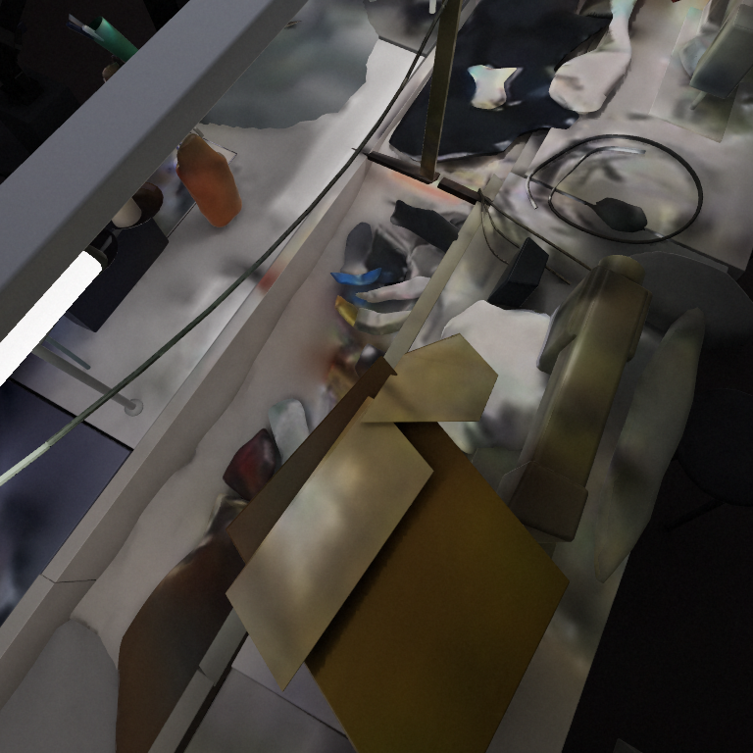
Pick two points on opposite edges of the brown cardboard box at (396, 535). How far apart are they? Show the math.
True size ≈ 37.6 cm
Opposite edges: (298, 447), (532, 656)
Size in pixels = sqrt((532 - 298)^2 + (656 - 447)^2) = 314 px
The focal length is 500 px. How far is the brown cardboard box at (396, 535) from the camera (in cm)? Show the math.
Distance = focal length * true size / size in pixels = 500 * 37.6 / 314 = 59.9 cm
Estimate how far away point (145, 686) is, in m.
0.878
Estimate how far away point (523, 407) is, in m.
0.945
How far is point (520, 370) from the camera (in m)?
0.966
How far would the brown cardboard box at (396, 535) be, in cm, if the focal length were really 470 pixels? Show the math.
Distance = focal length * true size / size in pixels = 470 * 37.6 / 314 = 56.3 cm
